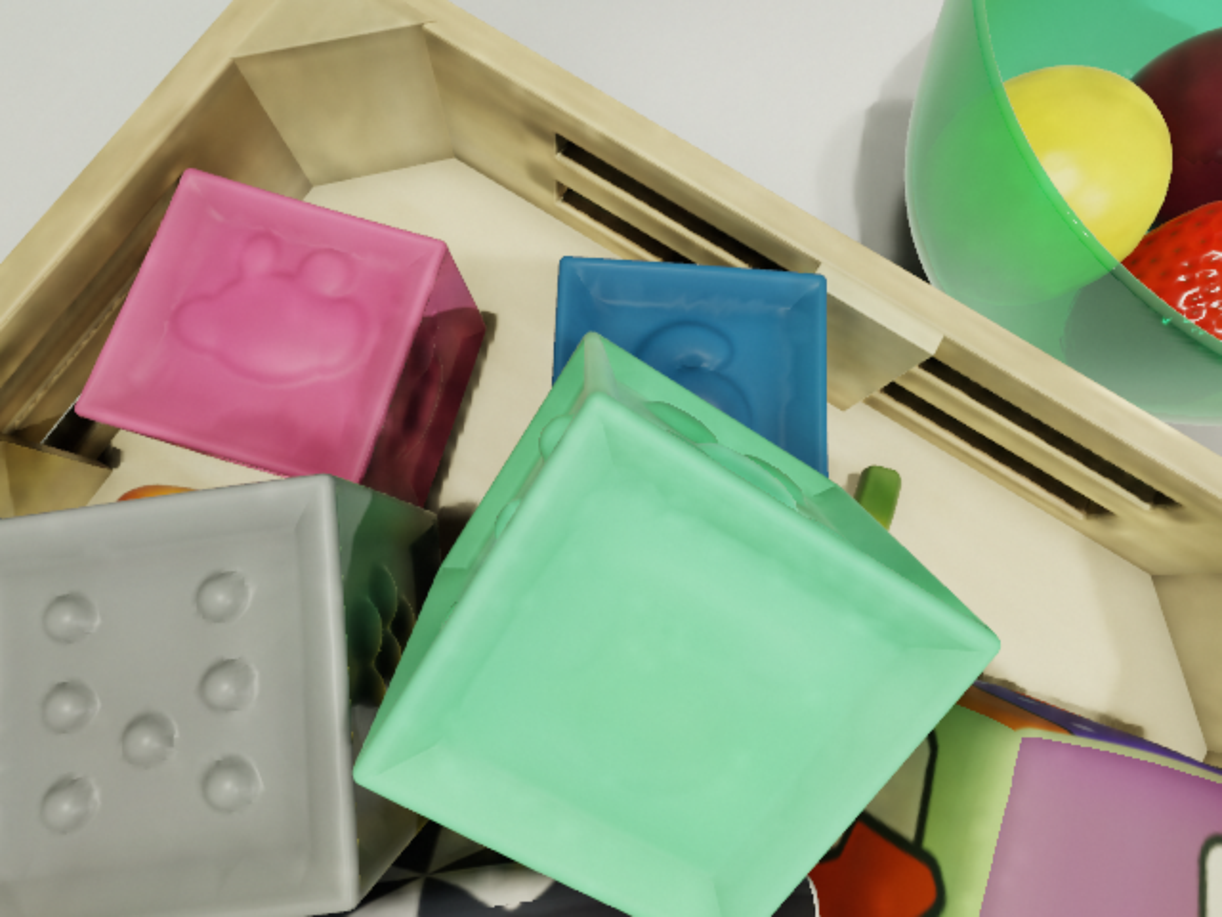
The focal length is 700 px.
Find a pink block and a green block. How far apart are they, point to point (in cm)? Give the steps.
Pink block: at (264, 314), depth ≈ 13.5 cm
Green block: at (701, 585), depth ≈ 7.8 cm
Difference across the image ≈ 8.7 cm
Depth difference = 13.5 − 7.8 = 5.7 cm
Total distance = √(difference across the image² + depth difference²) = √(8.7² + 5.7²) = 10.4 cm
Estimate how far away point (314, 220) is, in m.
0.139
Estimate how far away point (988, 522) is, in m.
0.190
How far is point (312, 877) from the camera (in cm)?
8.6
